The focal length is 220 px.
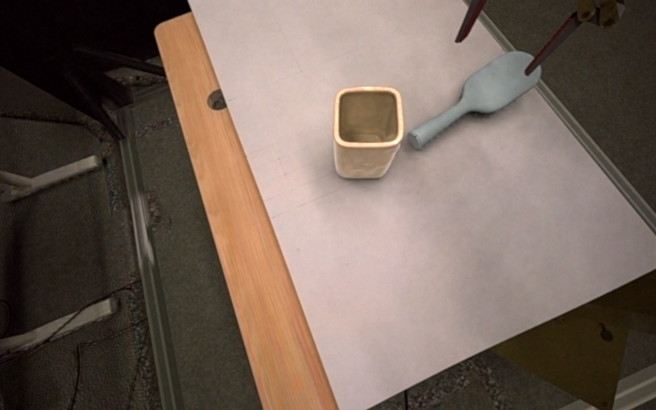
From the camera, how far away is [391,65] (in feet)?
1.33

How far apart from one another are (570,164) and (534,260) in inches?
6.45

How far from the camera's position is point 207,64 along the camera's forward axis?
456mm

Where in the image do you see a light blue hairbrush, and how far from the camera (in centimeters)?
(500, 93), 33.3 centimeters

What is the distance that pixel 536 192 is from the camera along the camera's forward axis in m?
0.33

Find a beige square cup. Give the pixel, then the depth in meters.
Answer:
(374, 145), 0.251 meters

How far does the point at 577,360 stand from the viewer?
60.9cm

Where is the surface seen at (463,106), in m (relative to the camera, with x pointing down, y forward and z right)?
(-0.151, 0.342, 0.207)

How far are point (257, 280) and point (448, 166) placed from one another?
34.8 centimetres

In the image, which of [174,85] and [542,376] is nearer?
[174,85]

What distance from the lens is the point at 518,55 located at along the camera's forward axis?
0.34 metres

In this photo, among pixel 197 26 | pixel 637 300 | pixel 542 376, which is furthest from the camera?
pixel 542 376

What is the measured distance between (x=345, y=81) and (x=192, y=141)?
301 mm

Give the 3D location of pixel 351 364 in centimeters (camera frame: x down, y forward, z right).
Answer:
(20.8, 29.2, 3.0)

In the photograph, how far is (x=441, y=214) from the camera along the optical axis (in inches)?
13.18

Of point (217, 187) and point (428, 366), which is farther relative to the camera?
point (217, 187)

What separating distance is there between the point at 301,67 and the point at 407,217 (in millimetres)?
332

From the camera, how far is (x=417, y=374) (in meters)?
0.28

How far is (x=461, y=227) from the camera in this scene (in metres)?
0.33
